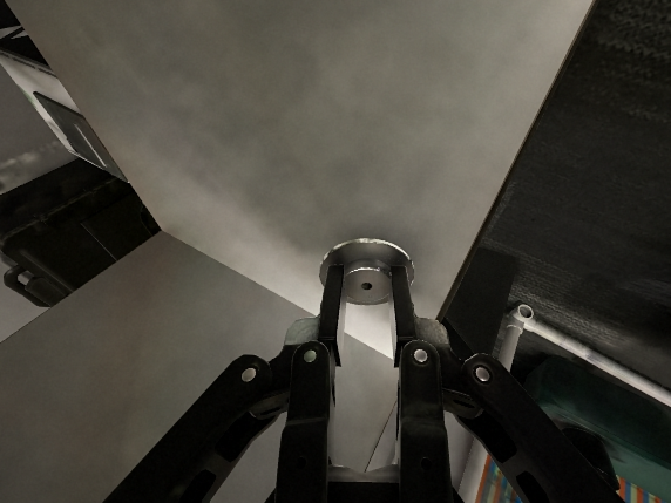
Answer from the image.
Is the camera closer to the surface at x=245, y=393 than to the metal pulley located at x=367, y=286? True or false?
True.

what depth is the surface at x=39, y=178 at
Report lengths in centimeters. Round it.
96 cm.

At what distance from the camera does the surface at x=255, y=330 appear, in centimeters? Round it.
28 cm.

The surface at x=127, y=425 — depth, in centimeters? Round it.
24 cm.

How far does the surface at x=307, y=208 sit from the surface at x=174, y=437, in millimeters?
114 mm.

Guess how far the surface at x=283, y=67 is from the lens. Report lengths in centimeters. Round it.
12 cm.

